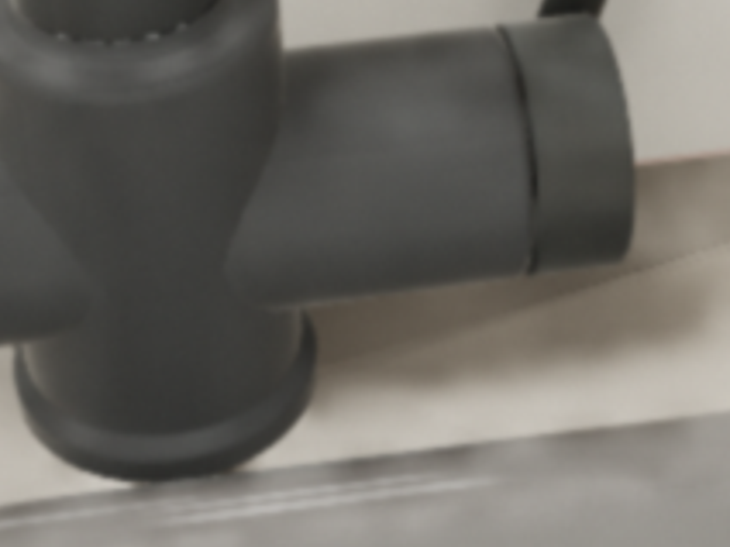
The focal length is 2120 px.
In this image, the depth of the spot at (x=167, y=445) is roughly 0.223 m.
The z-distance from the camera to the dark grey tap at (x=587, y=215) is 0.215 m.
The depth of the spot at (x=476, y=184) is 0.211 m.
The distance between the lens and the spot at (x=1, y=104) is 0.200 m.
The spot at (x=167, y=43) sits 0.197 m from the camera.
The spot at (x=339, y=493) sits 0.217 m from the camera.
